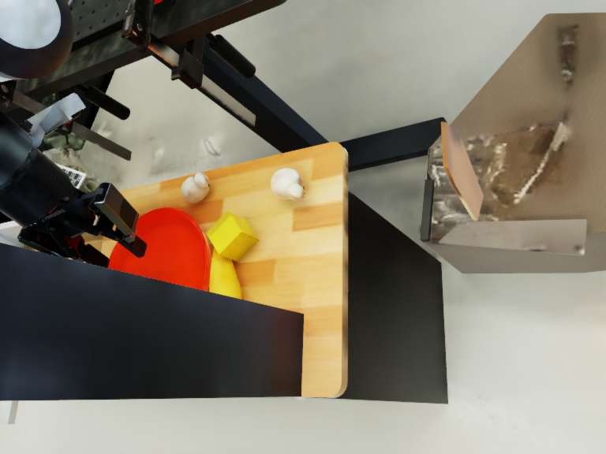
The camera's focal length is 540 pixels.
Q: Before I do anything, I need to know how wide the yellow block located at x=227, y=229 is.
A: Somewhere near 5.1 cm.
